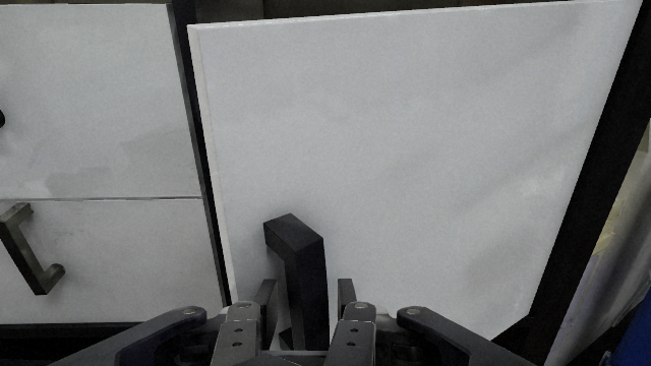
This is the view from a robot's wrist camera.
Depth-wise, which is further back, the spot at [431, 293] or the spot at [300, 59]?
the spot at [431, 293]
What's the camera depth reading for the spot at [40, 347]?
0.559 meters
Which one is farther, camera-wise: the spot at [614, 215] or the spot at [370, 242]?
the spot at [614, 215]
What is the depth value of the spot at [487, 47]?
0.203 meters
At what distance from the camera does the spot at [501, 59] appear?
0.214 meters
